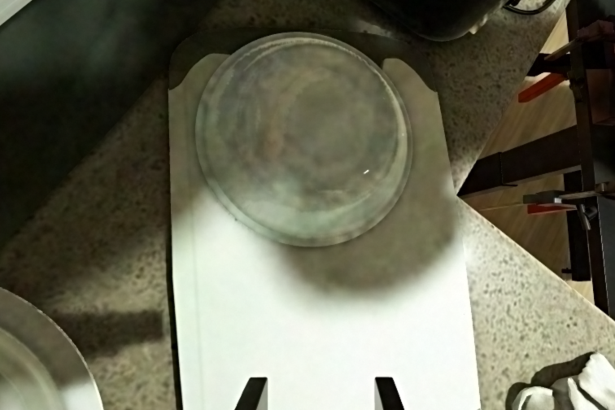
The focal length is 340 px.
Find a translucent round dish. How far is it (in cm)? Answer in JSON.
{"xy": [296, 133], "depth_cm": 23.7}
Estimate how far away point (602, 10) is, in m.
0.497
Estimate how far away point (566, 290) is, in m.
0.340
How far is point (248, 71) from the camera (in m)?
0.244
